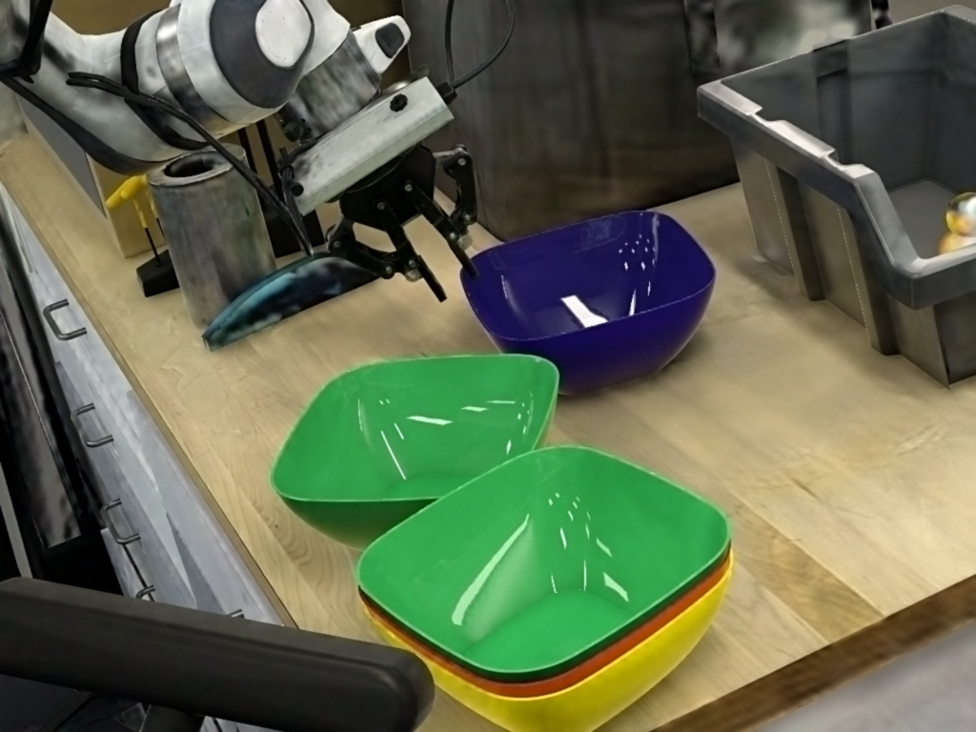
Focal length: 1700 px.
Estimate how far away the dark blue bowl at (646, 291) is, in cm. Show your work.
Actual size ≈ 19.9 cm
Edge pixels: (487, 334), (715, 269)
Apparent size = √((715 − 487)² + (334 − 269)²) = 237 px
Distance from the camera = focal length × actual size / apparent size = 1700 × 19.9 / 237 = 142.7 cm
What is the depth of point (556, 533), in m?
1.14
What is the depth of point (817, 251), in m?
1.43
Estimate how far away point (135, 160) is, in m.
1.21
